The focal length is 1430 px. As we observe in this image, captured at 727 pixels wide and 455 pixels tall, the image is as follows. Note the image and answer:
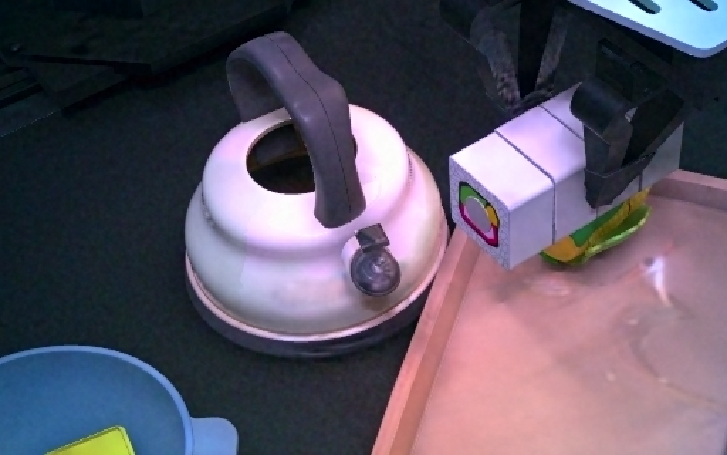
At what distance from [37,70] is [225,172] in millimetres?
182

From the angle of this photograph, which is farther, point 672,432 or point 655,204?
point 655,204

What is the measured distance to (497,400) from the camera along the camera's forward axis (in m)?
0.62

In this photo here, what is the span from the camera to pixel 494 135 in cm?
56.2

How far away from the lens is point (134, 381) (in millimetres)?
594

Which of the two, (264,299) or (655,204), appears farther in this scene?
(655,204)

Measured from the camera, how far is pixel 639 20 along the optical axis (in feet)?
1.50

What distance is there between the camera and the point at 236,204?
628 millimetres

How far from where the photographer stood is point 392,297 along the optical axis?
63.8 centimetres

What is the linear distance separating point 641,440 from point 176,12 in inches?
14.09

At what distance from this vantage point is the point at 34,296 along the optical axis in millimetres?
690

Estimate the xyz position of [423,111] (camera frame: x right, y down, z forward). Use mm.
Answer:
(32, -61, 757)

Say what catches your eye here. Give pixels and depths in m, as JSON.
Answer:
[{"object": "white segmented block", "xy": [557, 138], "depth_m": 0.557}, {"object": "kettle", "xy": [304, 212], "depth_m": 0.618}]

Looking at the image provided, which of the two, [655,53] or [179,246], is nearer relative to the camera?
[655,53]

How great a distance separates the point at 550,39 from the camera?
1.846 ft

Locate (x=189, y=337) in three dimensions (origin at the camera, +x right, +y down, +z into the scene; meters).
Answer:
(-0.080, 0.051, 0.662)

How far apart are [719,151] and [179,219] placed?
0.27 metres

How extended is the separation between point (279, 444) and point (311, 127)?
0.454ft
